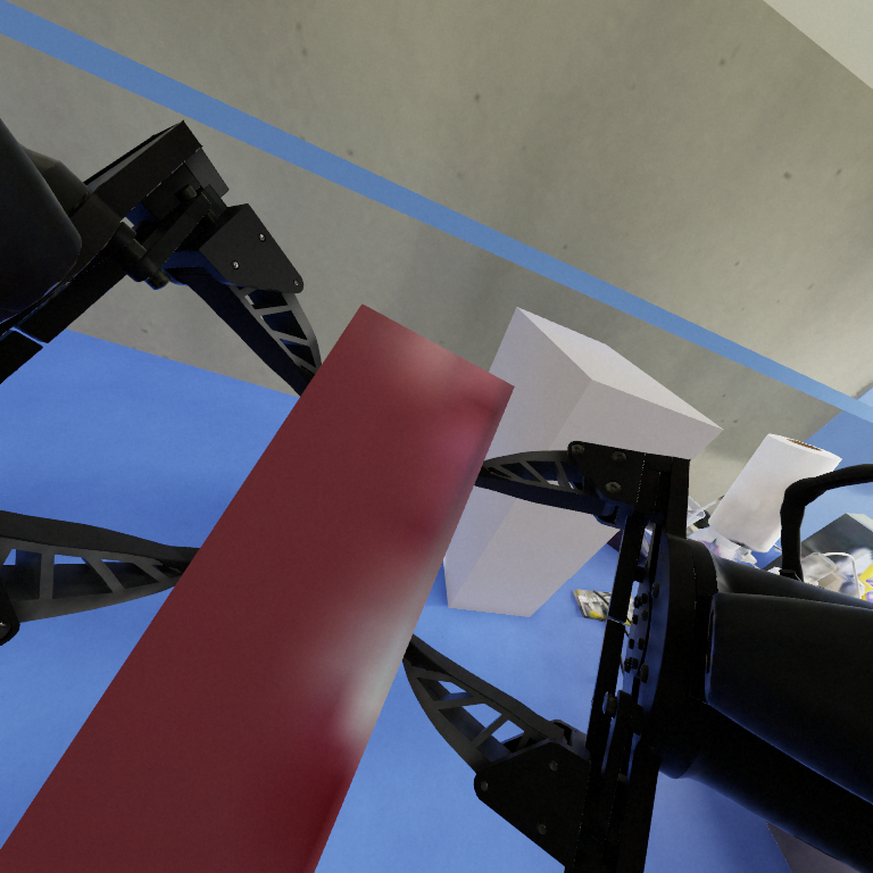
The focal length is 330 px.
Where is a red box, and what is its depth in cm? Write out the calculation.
Location: (315, 524)
Opposite edges: (180, 578), (380, 711)
Size in pixels = √((380 − 180)² + (711 − 578)²) = 240 px
Physical size ≈ 8.8 cm
Depth = focal length × physical size ÷ size in pixels = 330 × 8.8 ÷ 240 = 12.1 cm
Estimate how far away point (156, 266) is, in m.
0.087
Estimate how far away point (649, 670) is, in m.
0.101
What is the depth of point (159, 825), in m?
0.102
